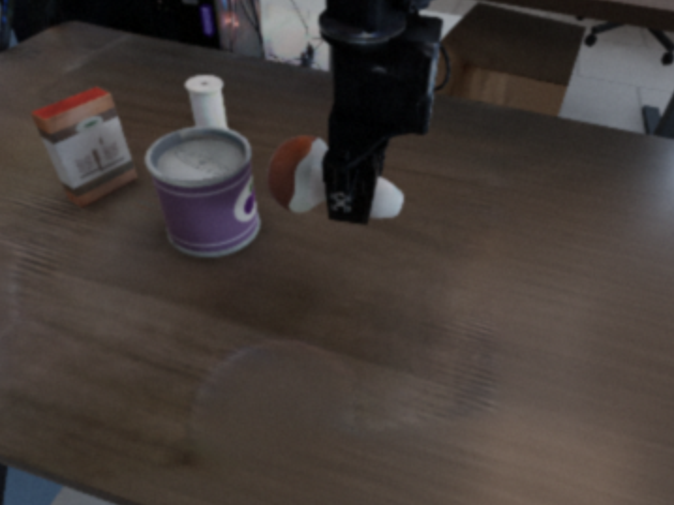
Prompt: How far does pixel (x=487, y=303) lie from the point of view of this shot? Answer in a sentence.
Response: Pixel (x=487, y=303) has a depth from the camera of 0.322 m.

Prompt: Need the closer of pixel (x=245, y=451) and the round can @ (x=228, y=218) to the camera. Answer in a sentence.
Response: Of pixel (x=245, y=451) and the round can @ (x=228, y=218), the one in front from the camera's view is pixel (x=245, y=451).

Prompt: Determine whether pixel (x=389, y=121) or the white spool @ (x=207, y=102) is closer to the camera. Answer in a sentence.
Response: Of pixel (x=389, y=121) and the white spool @ (x=207, y=102), the shallower in depth is pixel (x=389, y=121).

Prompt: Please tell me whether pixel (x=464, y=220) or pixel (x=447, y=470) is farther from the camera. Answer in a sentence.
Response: Seen from the camera, of pixel (x=464, y=220) and pixel (x=447, y=470) the further one is pixel (x=464, y=220).

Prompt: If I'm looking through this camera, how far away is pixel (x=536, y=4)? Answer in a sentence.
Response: The range from the camera to pixel (x=536, y=4) is 0.387 m.

